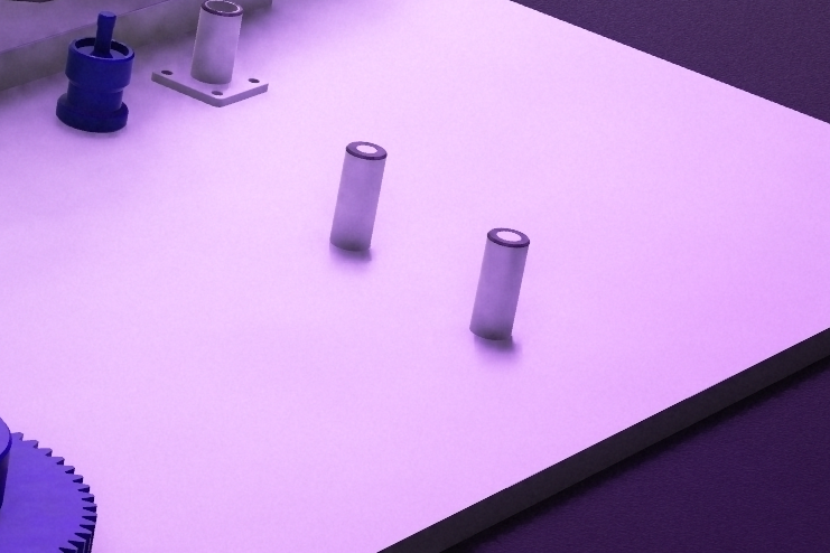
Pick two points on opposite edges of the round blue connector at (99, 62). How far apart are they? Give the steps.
True size ≈ 2.3 cm
Edges: (88, 131), (108, 11)
Apparent size = √((108 - 88)² + (131 - 11)²) = 122 px
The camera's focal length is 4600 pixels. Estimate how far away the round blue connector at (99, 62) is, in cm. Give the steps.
Depth = focal length · true size / apparent size = 4600 · 2.3 / 122 = 86.7 cm
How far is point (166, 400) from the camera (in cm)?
76.8
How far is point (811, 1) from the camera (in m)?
1.041
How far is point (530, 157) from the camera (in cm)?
90.1
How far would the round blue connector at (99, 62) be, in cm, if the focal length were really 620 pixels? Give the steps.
Depth = focal length · true size / apparent size = 620 · 2.3 / 122 = 11.7 cm
